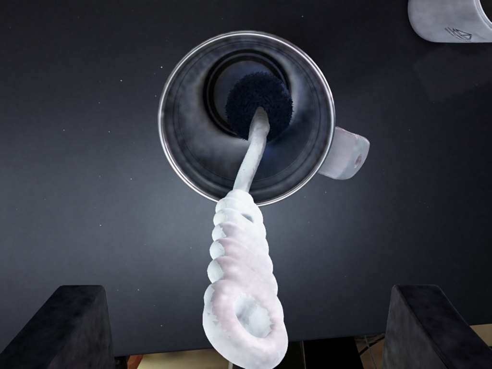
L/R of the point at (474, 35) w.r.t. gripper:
right
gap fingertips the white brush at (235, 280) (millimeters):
30
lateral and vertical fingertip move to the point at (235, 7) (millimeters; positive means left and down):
11, -106
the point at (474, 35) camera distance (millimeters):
290
